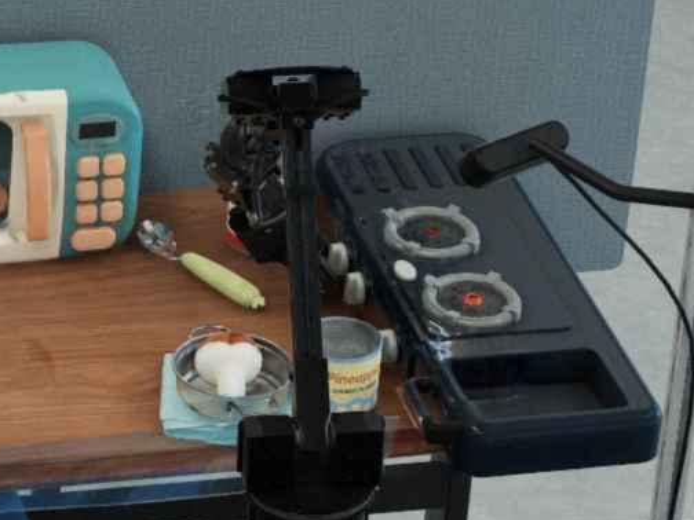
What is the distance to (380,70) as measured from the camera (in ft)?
14.757

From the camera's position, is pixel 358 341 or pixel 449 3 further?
pixel 449 3

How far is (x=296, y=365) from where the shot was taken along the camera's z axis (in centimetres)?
391.3

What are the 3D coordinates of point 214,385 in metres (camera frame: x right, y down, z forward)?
(-0.106, 0.101, 4.205)

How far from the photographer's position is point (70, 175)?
433.2 centimetres

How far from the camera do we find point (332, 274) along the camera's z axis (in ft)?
14.192

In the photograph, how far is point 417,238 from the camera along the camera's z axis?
171.28 inches

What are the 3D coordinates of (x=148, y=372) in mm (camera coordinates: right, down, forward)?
(-160, 90, 4233)

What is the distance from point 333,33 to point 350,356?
39.3 cm

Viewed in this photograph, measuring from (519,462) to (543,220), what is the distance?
1.099ft

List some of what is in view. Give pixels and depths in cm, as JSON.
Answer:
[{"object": "spoon", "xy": [238, 292], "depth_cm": 432.6}]

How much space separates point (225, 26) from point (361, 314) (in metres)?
0.284

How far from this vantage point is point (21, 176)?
4.330 meters

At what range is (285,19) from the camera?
14.587ft

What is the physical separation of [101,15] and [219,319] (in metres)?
0.285

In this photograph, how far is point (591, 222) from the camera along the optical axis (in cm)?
463.8
